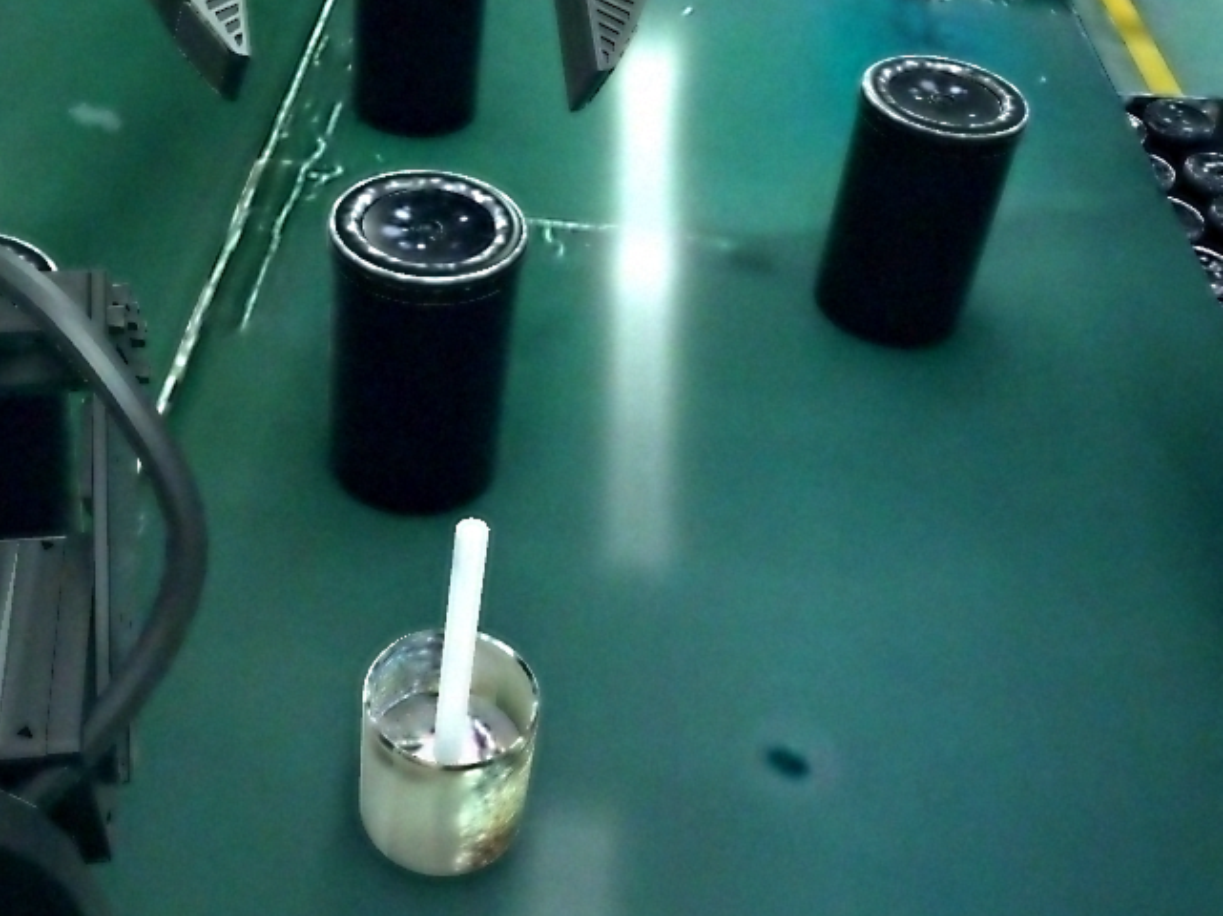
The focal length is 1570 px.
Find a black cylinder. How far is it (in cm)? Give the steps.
Position in the image: (926, 262)
Endpoints: (865, 341), (958, 61)
Apparent size = sqrt((958 - 865)^2 + (341 - 61)^2) = 295 px
Actual size: about 11.4 cm
Depth = focal length * actual size / apparent size = 1570 * 11.4 / 295 = 60.7 cm
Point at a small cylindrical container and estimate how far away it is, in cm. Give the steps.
Position in the image: (464, 798)
Endpoints: (362, 693), (539, 700)
Apparent size = sqrt((539 - 362)^2 + (700 - 693)^2) = 177 px
Actual size: about 4.6 cm
Depth = focal length * actual size / apparent size = 1570 * 4.6 / 177 = 40.8 cm
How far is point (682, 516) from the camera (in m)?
0.54
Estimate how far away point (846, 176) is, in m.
0.61
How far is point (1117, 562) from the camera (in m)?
0.54
